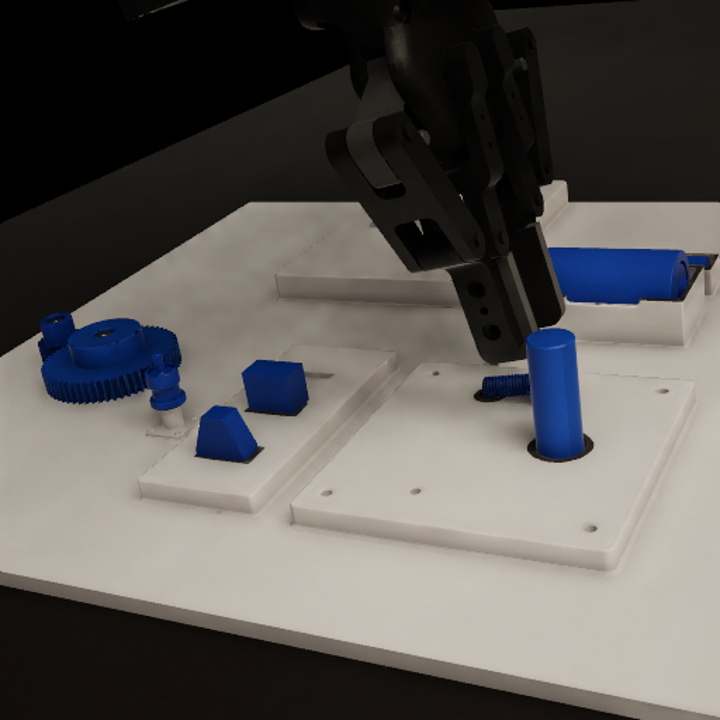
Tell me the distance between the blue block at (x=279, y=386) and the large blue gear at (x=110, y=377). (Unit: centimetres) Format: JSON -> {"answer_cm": 9.8}
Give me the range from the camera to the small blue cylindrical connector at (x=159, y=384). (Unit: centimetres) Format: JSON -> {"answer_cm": 45.2}
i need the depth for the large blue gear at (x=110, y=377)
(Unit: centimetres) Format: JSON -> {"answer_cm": 50.0}
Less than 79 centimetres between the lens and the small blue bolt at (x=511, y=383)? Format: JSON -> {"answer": true}
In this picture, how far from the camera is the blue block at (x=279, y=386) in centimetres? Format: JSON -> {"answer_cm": 44.0}
